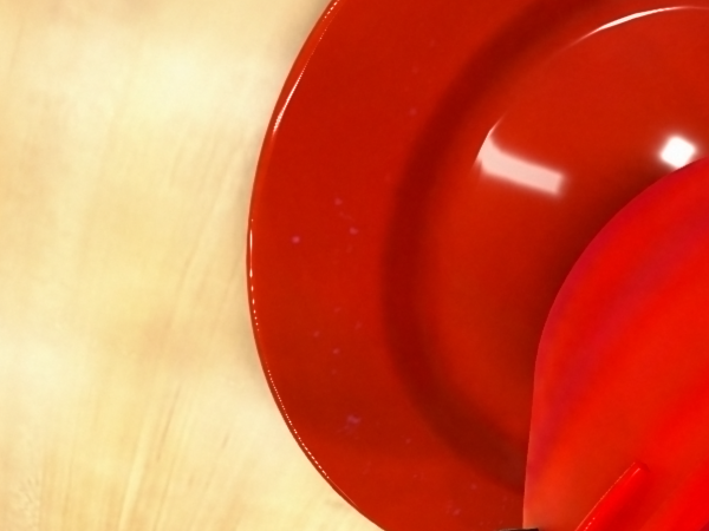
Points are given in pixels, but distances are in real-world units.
What's the as-the-crow-flies distance from the spot at (x=554, y=472) to the spot at (x=511, y=453)? Round it.
Around 5 inches
What's the as-the-crow-flies distance from the spot at (x=245, y=513) to the spot at (x=457, y=290)? Round it.
Around 5 inches
What's the as-the-crow-flies distance from the spot at (x=254, y=446) to the spot at (x=218, y=200)? Round it.
Around 3 inches
How far is the spot at (x=554, y=472) from where the picture was taken? Round it.
Around 3 inches
